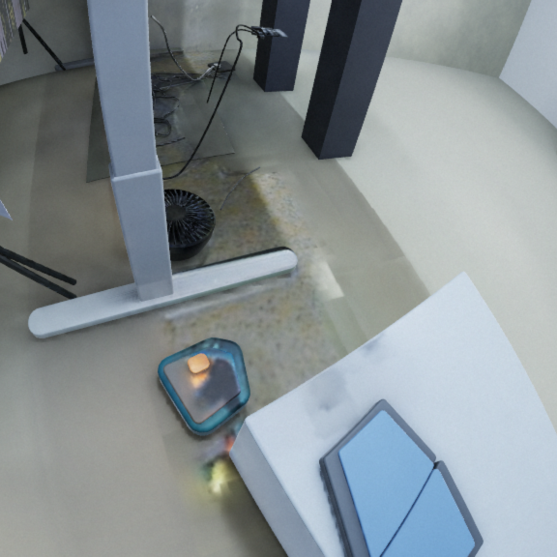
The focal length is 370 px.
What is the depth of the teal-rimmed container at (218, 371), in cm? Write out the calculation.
Real size ~ 16.1 cm
Opposite edges: (173, 403), (245, 367)
Size in the image = sqrt((245 - 173)**2 + (403 - 367)**2) = 80 px
Depth = focal length * real size / size in the image = 370 * 16.1 / 80 = 74.5 cm
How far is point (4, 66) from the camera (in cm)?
140.7
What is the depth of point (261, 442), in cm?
40.1
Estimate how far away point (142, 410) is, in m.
0.711
